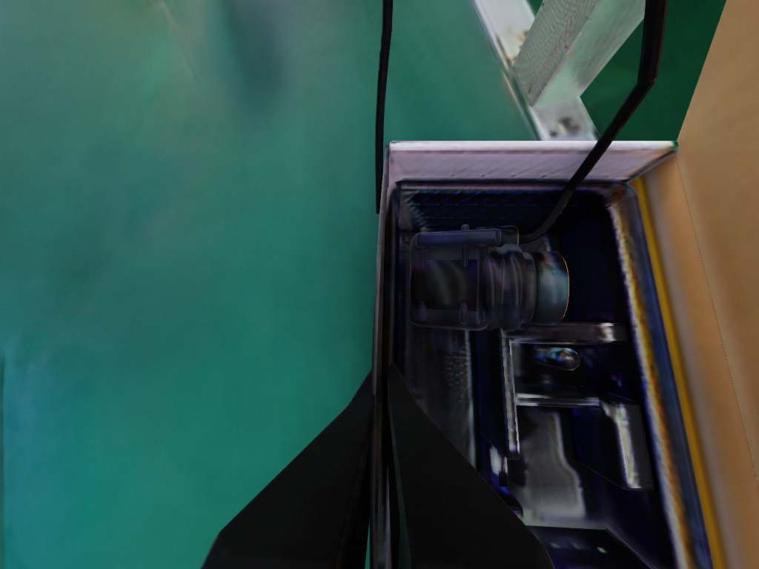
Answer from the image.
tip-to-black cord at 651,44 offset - 73mm to the right / 116mm up / 7mm forward
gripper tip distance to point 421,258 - 55mm
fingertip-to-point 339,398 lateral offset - 29mm to the left
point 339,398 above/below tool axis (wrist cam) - 46mm down
